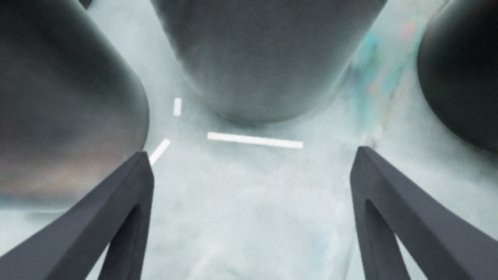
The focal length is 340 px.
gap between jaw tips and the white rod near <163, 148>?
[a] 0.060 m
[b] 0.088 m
[b] 0.088 m
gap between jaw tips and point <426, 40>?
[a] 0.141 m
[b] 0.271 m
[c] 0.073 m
[a] 0.141 m
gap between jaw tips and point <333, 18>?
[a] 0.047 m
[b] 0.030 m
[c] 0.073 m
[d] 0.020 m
[a] 0.047 m
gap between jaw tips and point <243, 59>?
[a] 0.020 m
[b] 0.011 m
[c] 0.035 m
[c] 0.035 m
